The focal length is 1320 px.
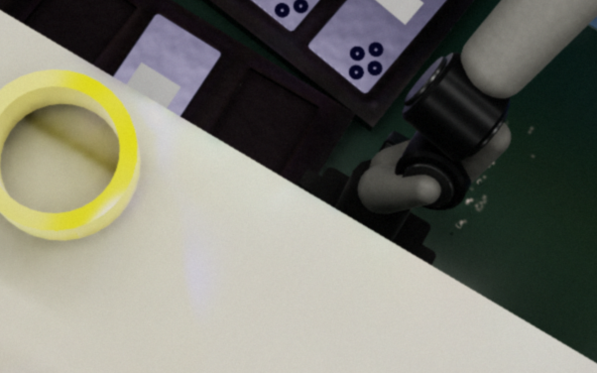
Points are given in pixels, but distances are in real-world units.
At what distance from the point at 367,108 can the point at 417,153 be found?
0.895 ft

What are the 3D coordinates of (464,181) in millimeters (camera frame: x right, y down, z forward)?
(126, -4, 998)

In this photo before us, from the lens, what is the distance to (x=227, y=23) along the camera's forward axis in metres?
1.292

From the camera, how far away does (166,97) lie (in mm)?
1248

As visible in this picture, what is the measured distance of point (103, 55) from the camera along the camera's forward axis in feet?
4.105

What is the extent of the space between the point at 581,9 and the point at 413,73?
0.367 metres

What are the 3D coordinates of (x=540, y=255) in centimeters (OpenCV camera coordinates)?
(23.6, 6.7, 127.7)

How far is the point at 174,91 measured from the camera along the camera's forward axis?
49.20 inches

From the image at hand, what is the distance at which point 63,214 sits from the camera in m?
0.750

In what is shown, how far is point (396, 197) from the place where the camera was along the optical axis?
3.336 feet

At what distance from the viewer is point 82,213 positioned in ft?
2.465

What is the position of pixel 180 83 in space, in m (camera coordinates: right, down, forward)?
(-0.111, -0.097, 1.252)

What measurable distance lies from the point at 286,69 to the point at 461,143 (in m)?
0.361

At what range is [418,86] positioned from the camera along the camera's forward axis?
97.5cm

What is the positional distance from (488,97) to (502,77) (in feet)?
0.069

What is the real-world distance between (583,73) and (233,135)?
356 mm

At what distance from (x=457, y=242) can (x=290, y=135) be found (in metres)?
0.192

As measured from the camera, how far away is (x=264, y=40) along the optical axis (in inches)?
50.00
